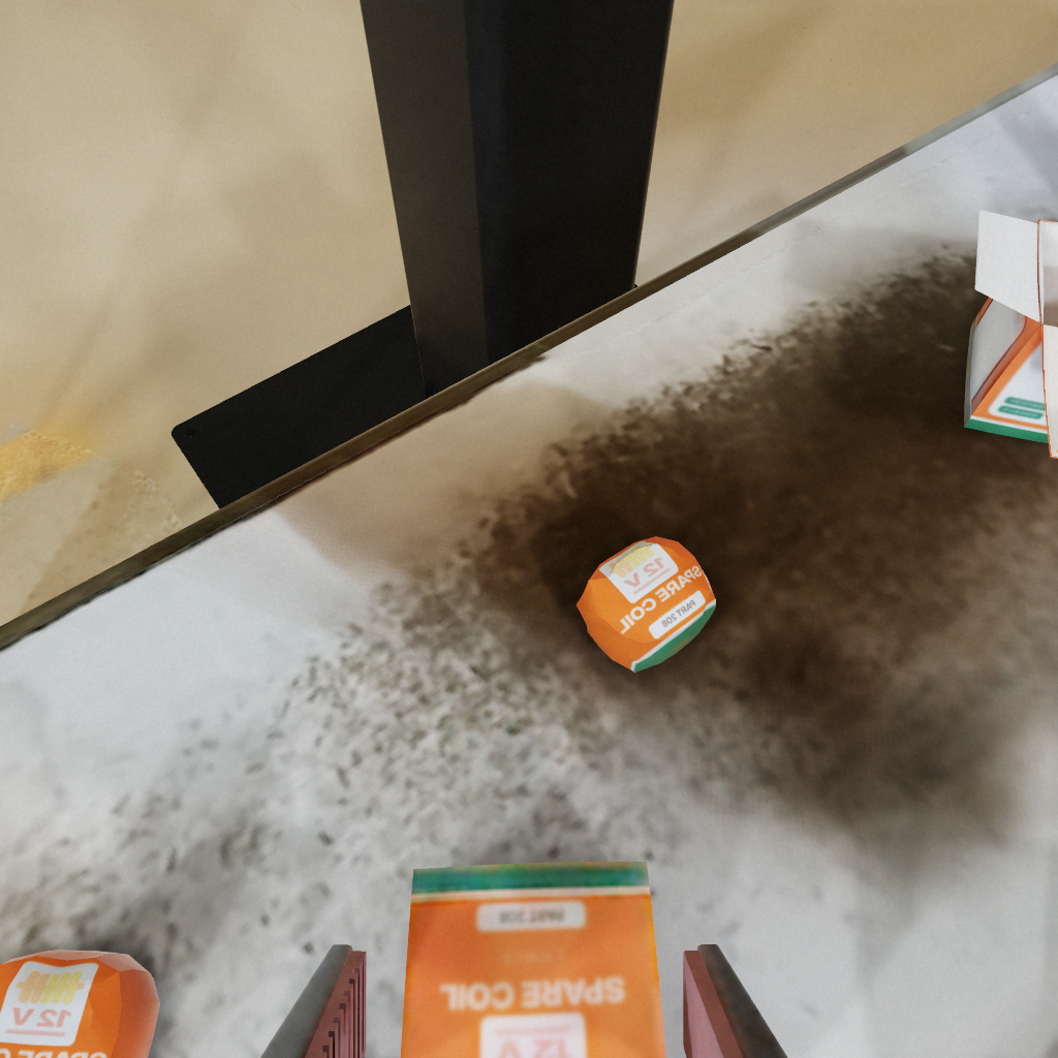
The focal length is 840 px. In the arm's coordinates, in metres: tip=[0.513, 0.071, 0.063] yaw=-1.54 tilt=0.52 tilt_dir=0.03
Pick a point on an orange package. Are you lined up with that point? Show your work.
Orange package: at (652, 579)
Where the gripper would land: (526, 988)
Offset right in the picture ≈ 0.034 m
Offset up in the picture ≈ 0.096 m
Picture right, in the arm's axes = (cos(yaw), sin(yaw)) = (cos(-1.54), sin(-1.54)) = (0.031, -1.000)
Picture up, in the arm's axes = (-sin(yaw), cos(yaw)) = (1.000, 0.031)
Move = offset right * picture right + offset up * picture up = 0.034 * (0.031, -1.000) + 0.096 * (1.000, 0.031) = (0.097, -0.031) m
New position = tip + move = (0.513, 0.071) + (0.097, -0.031) = (0.610, 0.040) m
Length of the move = sqrt(0.097^2 + (-0.031)^2) = 0.102 m
Lined up (within 0.02 m)? 0.102 >= 0.02, so no
